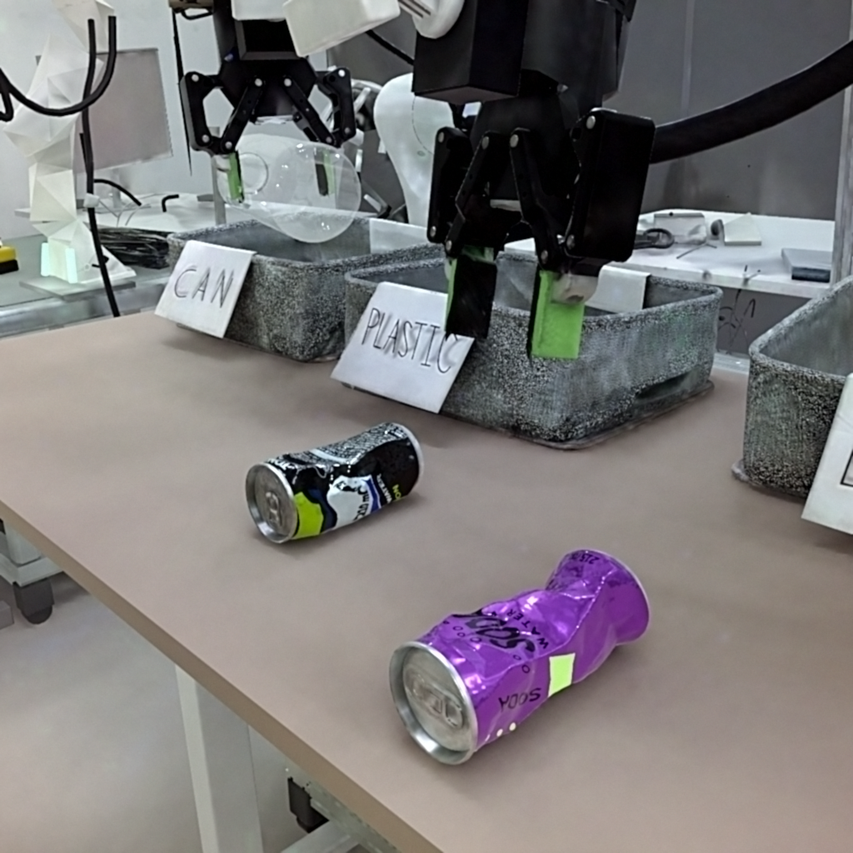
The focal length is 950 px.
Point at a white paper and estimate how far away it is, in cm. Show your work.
Pixel: (401, 371)
Endpoints: (383, 395), (434, 293)
Apparent size = √((434 − 383)² + (395 − 293)²) = 114 px
True size ≈ 9.5 cm
Depth = focal length × true size / apparent size = 950 × 9.5 / 114 = 79.2 cm
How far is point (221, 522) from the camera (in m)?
0.625
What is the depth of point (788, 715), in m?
0.420
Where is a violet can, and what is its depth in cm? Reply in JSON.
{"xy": [435, 697], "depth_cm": 39.3}
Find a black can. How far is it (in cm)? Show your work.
Pixel: (317, 506)
Endpoints: (249, 510), (423, 456)
Apparent size = √((423 − 249)² + (510 − 456)²) = 182 px
True size ≈ 11.9 cm
Depth = focal length × true size / apparent size = 950 × 11.9 / 182 = 62.1 cm
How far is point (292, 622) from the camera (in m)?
0.506
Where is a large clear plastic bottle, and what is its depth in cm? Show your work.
Pixel: (291, 193)
Endpoints: (271, 227), (310, 141)
Apparent size = √((310 − 271)² + (227 − 141)²) = 94 px
True size ≈ 7.6 cm
Depth = focal length × true size / apparent size = 950 × 7.6 / 94 = 76.8 cm
